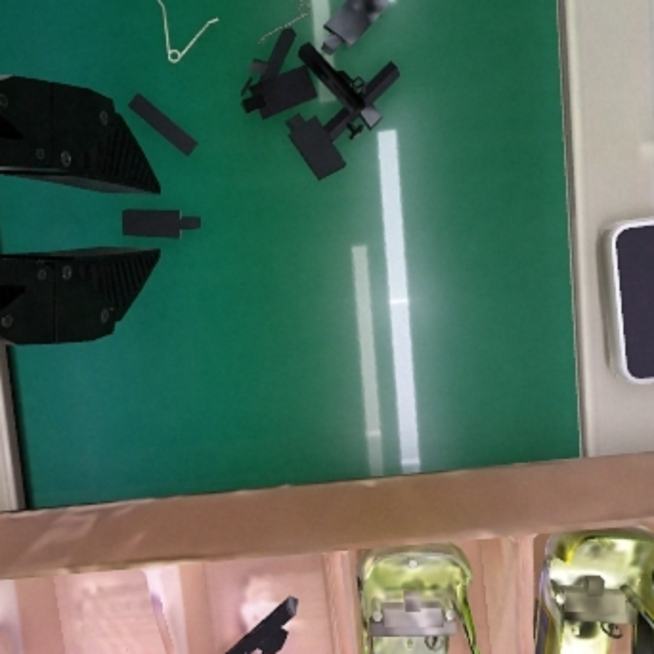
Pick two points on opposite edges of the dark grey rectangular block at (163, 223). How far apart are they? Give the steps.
Actual span ~ 4.1 cm
Endpoints: (122, 222), (200, 225)
Apparent span = sqrt((200 - 122)**2 + (225 - 222)**2) = 78 px
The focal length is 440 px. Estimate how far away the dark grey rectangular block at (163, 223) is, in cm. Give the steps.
Distance = focal length * actual span / apparent span = 440 * 4.1 / 78 = 23.1 cm
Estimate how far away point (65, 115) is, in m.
0.130
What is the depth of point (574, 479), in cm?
20.6
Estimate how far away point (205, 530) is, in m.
0.200
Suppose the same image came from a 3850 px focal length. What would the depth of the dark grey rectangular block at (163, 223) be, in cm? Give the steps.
Distance = focal length * actual span / apparent span = 3850 * 4.1 / 78 = 202.4 cm
